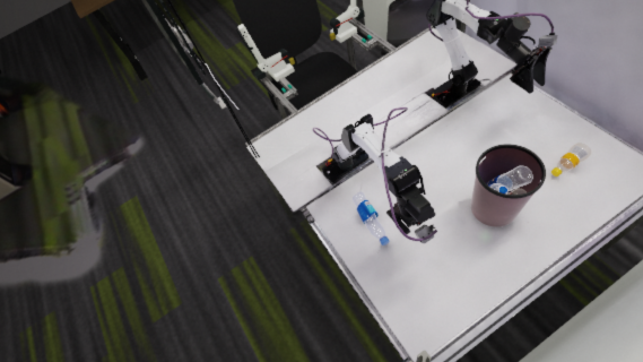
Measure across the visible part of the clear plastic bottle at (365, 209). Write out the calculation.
Actual span ~ 21.2 cm
Edge pixels: (357, 192), (381, 240)
Apparent span = sqrt((381 - 357)**2 + (240 - 192)**2) = 54 px
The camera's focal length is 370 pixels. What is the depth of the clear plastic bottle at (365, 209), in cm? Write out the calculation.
Depth = focal length * actual span / apparent span = 370 * 21.2 / 54 = 145.3 cm
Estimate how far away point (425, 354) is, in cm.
39.8
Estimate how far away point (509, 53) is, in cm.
125.7
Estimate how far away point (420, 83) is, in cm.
171.9
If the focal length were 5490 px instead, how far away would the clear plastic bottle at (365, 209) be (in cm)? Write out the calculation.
Depth = focal length * actual span / apparent span = 5490 * 21.2 / 54 = 2155.3 cm
